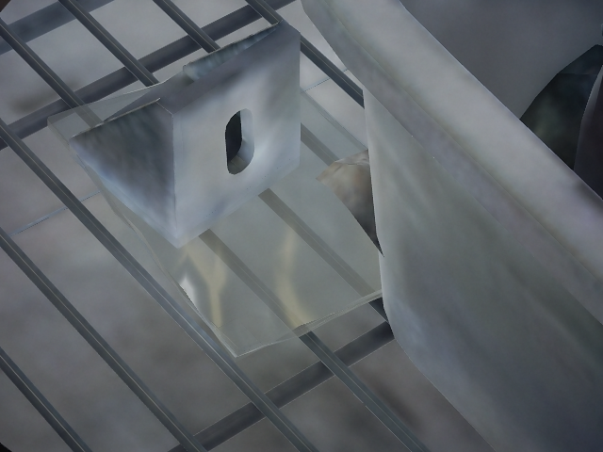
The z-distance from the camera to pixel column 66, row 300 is 528 mm.
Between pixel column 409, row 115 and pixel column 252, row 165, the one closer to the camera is pixel column 409, row 115.
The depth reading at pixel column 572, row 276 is 379 mm.
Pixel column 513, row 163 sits 390 mm from the camera.
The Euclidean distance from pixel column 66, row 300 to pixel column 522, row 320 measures 130 mm.
